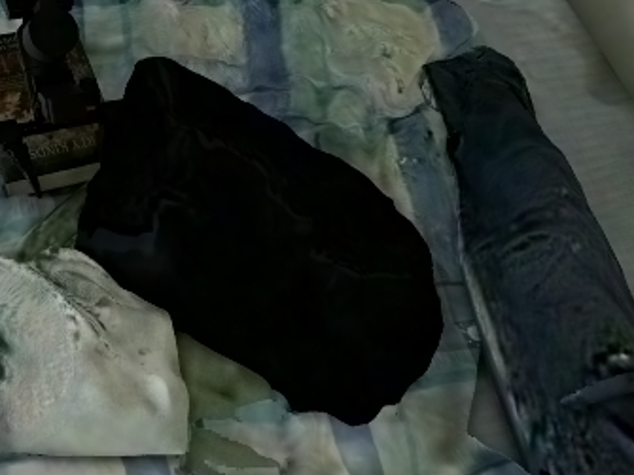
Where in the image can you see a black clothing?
(301, 260)

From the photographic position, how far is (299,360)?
122.6cm

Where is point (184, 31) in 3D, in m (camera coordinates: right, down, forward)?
(-0.192, -0.297, 1.517)

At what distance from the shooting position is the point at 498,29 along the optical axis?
1.74 meters

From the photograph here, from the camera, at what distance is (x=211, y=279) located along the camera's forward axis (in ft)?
3.96

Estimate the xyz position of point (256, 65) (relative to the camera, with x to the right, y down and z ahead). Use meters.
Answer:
(-0.089, -0.249, 1.531)

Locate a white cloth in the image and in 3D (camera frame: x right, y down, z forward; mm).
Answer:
(67, 388), at (-269, 163, 1107)

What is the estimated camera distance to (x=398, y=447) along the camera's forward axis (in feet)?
4.04

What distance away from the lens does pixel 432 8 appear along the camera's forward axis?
164.0cm

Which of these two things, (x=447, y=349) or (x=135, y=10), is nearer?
(x=447, y=349)

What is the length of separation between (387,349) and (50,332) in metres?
0.40

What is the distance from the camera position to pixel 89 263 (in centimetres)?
121.2

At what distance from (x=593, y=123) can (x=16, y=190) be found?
882 millimetres

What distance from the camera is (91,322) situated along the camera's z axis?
1.14 m

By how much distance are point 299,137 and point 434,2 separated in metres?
0.36

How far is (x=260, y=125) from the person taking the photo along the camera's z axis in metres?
1.35

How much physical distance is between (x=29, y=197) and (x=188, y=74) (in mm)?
255

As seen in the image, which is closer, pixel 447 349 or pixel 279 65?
pixel 447 349

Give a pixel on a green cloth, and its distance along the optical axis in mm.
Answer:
(233,381), 1225 mm
